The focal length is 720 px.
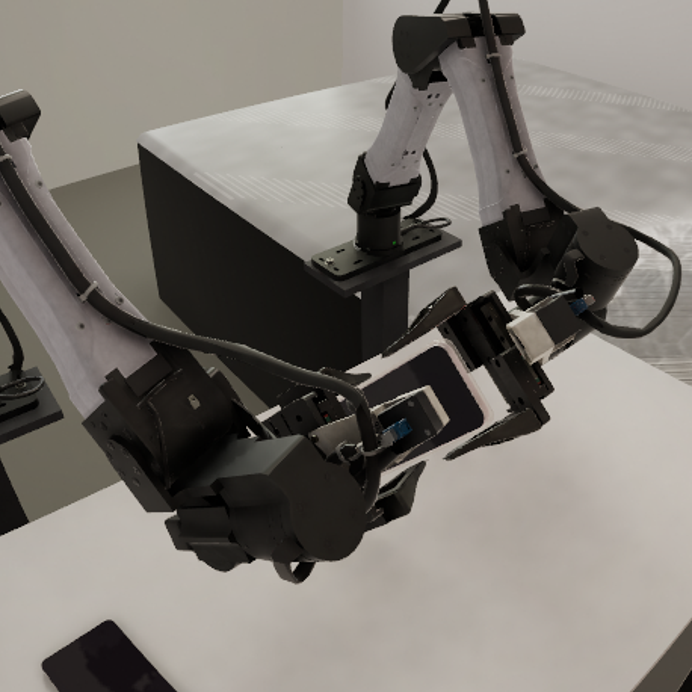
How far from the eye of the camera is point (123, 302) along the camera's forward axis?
1.423 feet

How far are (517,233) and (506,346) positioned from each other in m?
0.119

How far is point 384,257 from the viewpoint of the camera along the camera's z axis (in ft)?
3.288

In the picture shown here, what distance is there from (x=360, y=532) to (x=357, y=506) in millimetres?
15

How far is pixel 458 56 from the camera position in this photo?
0.637 m

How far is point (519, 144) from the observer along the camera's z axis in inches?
25.00

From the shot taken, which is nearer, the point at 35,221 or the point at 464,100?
the point at 35,221

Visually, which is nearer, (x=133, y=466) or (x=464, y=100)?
(x=133, y=466)

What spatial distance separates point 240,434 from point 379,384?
0.155 metres

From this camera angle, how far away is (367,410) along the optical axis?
0.440m

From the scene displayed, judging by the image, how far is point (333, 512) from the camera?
0.401m

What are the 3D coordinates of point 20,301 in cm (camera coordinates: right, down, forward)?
(-20.7, -2.1, 42.7)

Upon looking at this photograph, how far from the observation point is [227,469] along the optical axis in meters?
0.416

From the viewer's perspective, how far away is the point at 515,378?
569 mm

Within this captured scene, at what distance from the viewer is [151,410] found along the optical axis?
41.5 centimetres

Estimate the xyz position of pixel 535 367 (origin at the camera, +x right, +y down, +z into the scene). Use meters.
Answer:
(0.154, 0.020, 0.577)

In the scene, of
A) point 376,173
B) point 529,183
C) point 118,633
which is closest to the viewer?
point 118,633

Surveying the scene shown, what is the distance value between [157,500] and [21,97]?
0.272m

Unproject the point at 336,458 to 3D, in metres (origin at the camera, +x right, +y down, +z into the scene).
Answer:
(-0.007, 0.074, 0.471)

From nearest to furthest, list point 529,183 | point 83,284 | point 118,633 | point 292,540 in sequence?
1. point 292,540
2. point 83,284
3. point 118,633
4. point 529,183

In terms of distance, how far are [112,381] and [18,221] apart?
4.43 inches

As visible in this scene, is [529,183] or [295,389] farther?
[529,183]

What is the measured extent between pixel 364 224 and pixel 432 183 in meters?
0.140
